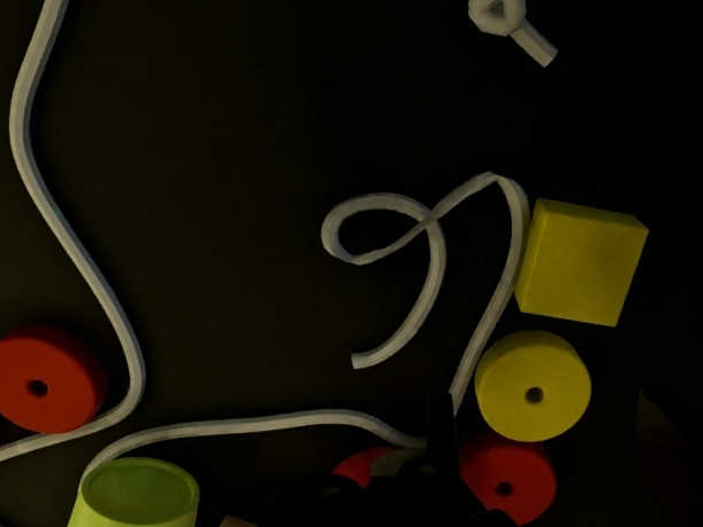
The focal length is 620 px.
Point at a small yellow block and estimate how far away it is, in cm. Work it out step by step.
Pixel: (573, 254)
Edges: (567, 319), (594, 208)
Apparent size = sqrt((594 - 567)**2 + (319 - 208)**2) = 114 px
Real size ~ 3.1 cm
Depth = focal length * real size / apparent size = 620 * 3.1 / 114 = 16.9 cm
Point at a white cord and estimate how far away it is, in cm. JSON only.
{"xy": [22, 140], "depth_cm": 16.4}
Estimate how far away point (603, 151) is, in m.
0.167
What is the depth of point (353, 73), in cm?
16.0
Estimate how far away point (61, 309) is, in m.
0.191
